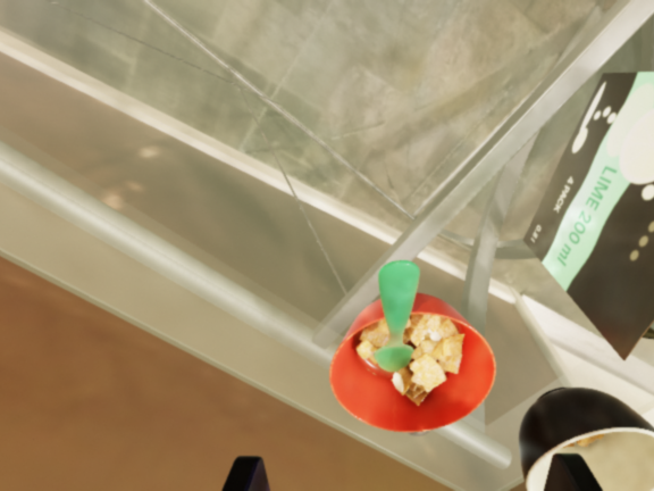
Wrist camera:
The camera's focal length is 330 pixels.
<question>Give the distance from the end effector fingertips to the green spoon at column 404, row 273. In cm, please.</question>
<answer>It's 8cm.</answer>
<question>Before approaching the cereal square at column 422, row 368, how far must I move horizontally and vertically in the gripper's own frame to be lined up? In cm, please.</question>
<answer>It's 3cm to the right and 8cm down.</answer>
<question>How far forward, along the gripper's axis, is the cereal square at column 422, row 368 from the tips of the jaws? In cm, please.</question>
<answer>About 13cm along the axis.</answer>
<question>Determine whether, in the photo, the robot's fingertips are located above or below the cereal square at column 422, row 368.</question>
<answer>In the photo, the robot's fingertips are below the cereal square at column 422, row 368.</answer>
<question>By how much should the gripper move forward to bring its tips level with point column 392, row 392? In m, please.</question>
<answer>It's 0.14m.</answer>
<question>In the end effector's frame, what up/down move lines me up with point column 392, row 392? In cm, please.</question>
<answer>Move the gripper 12cm down.</answer>
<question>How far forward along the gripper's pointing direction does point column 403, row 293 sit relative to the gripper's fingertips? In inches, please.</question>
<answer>About 3in, forward only.</answer>
